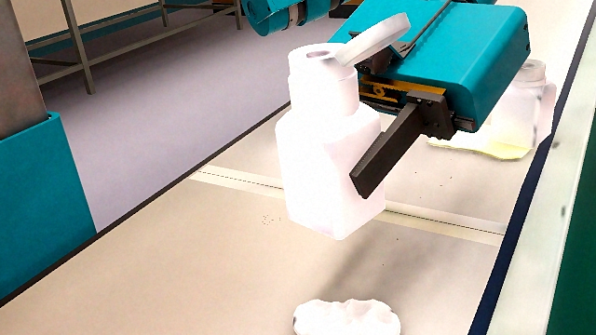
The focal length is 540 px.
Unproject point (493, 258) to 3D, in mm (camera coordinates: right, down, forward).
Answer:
(172, 80, 475)

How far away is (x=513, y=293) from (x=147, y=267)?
0.32 m

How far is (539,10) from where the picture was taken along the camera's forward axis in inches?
49.74

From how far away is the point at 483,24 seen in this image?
0.38 m

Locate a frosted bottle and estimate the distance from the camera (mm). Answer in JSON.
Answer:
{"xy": [510, 113], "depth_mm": 637}

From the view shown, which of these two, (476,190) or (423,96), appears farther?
(476,190)

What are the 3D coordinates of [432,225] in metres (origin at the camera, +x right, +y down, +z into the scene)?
(0.132, 0.057, 0.527)

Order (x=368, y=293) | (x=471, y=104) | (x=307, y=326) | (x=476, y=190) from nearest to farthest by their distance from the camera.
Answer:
(x=471, y=104), (x=307, y=326), (x=368, y=293), (x=476, y=190)

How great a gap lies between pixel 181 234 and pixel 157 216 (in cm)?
5.3

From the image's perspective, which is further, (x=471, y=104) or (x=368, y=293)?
(x=368, y=293)

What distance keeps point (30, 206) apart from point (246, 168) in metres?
0.25

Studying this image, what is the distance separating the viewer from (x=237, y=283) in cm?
47.6

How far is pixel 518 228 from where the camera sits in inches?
20.37

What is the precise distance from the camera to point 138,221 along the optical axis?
58.4 centimetres

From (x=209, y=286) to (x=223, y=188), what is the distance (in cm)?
17.7

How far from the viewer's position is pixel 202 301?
18.05 inches

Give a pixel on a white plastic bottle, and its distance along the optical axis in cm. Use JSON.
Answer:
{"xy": [327, 194], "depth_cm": 35.0}

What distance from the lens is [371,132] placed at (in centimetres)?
35.5

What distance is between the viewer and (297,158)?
35.7 centimetres
